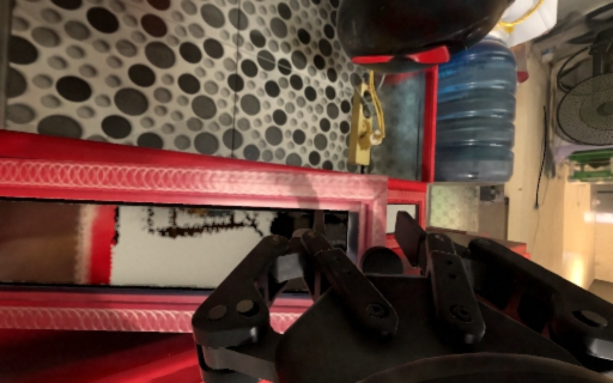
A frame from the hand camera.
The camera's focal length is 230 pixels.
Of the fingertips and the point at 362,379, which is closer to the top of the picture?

The fingertips.

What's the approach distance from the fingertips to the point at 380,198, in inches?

About 0.2 in.

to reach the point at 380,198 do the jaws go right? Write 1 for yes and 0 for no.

1

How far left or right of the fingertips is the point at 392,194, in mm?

123 mm to the right.

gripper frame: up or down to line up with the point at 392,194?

Down.

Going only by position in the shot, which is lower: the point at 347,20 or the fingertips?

The fingertips.

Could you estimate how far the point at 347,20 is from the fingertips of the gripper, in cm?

About 40.7 cm.

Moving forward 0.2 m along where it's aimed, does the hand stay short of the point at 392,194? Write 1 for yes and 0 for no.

1

